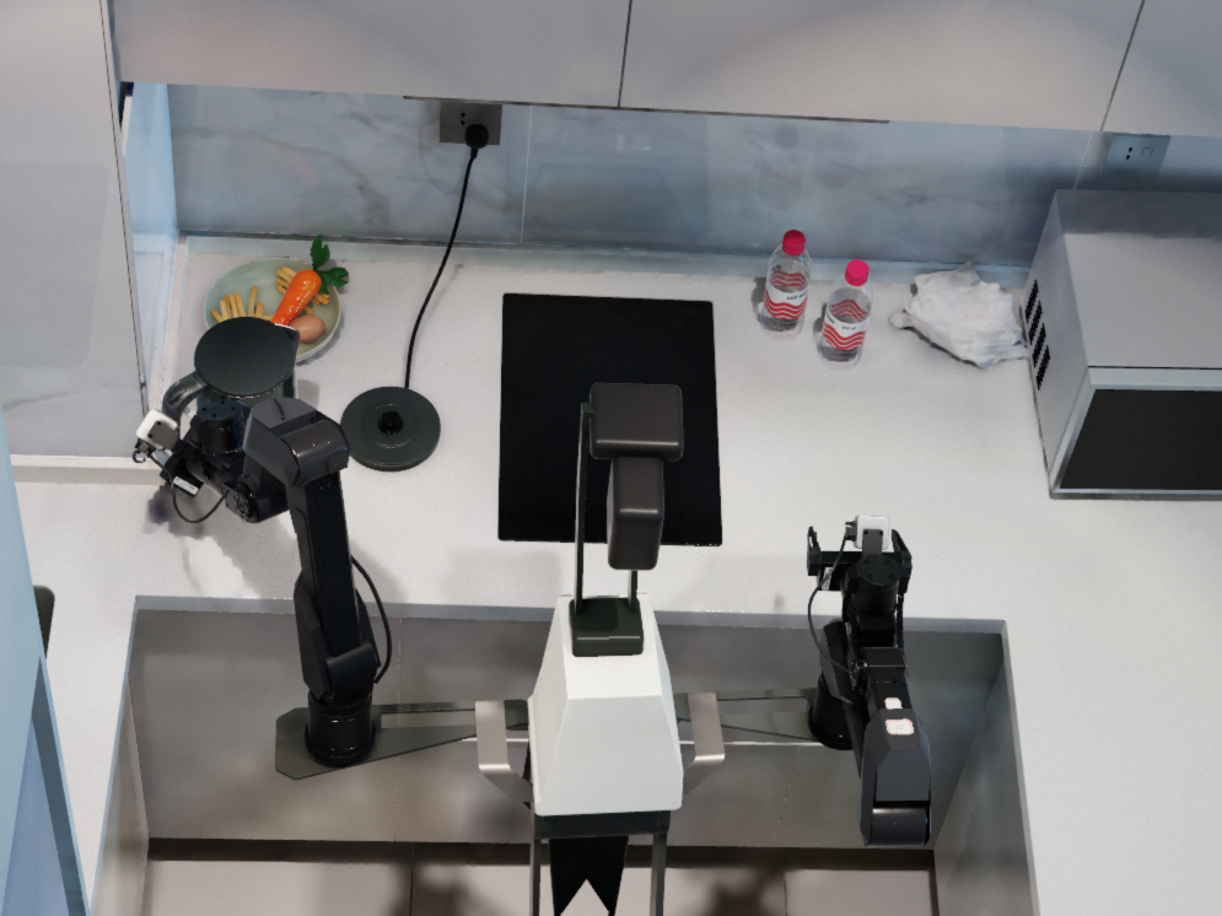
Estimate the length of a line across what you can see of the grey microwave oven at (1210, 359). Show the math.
Actual span ~ 43.0 cm
Opposite edges: (1209, 493), (1212, 194)
Span in the image = sqrt((1212 - 1209)**2 + (493 - 194)**2) = 299 px
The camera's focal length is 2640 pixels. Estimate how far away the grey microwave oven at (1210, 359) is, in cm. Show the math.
Distance from the camera = focal length * actual span / span in the image = 2640 * 43.0 / 299 = 379.7 cm
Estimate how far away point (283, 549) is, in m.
3.587
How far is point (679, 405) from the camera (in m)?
3.169
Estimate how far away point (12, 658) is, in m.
2.141
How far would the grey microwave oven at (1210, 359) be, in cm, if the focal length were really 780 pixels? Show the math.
Distance from the camera = focal length * actual span / span in the image = 780 * 43.0 / 299 = 112.2 cm
